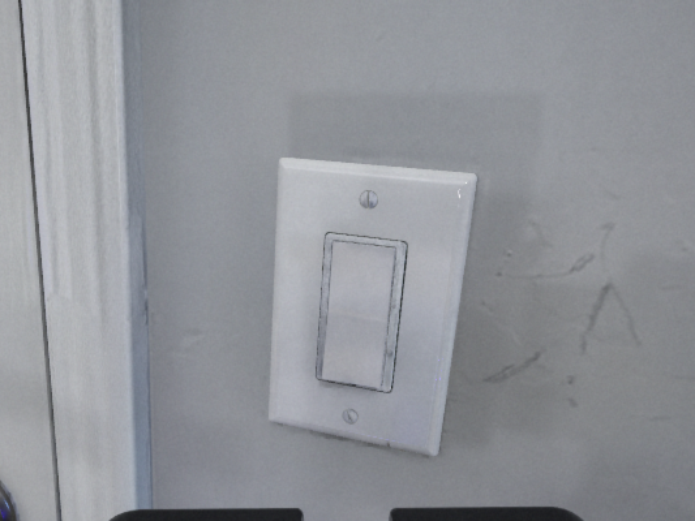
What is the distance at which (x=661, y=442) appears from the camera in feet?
0.602

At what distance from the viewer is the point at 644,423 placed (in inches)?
7.22

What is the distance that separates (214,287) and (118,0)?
12.4 centimetres

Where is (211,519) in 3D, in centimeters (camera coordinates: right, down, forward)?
(-1.3, 2.5, 4.4)

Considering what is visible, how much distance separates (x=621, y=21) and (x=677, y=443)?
160 millimetres

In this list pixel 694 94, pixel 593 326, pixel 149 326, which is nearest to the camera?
pixel 694 94

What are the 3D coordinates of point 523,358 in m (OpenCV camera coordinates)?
(0.072, 0.040, 0.189)

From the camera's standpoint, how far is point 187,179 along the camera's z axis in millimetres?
208

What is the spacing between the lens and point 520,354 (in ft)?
0.619

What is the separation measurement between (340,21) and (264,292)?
117mm

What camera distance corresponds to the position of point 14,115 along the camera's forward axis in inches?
9.12

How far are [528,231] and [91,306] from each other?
0.646 feet

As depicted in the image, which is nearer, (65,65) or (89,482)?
(65,65)

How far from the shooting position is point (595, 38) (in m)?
0.160

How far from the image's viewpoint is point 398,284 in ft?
0.611

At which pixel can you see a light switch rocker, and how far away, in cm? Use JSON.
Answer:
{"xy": [350, 280], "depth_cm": 18.9}

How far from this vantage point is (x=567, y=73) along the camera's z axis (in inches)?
6.46

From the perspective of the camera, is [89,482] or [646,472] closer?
[646,472]
